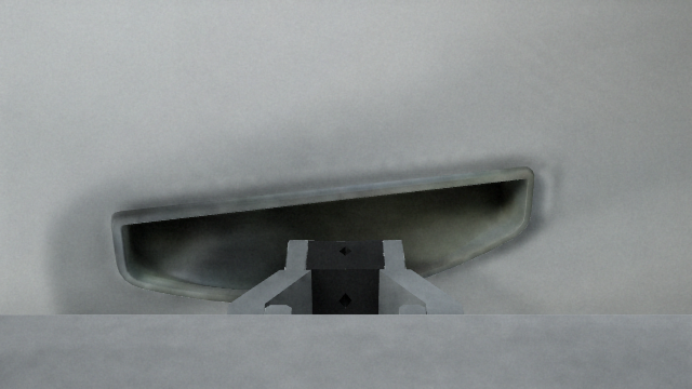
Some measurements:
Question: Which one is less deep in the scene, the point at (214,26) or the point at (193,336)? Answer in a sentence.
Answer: I'd say the point at (193,336).

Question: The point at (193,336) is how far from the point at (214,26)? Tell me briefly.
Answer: Estimated: 7.3cm.

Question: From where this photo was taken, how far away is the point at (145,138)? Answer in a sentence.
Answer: That's 18.9cm.

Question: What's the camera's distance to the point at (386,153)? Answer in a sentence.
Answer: I'd say 20.7cm.

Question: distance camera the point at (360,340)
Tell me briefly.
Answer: Roughly 14.9cm from the viewpoint.

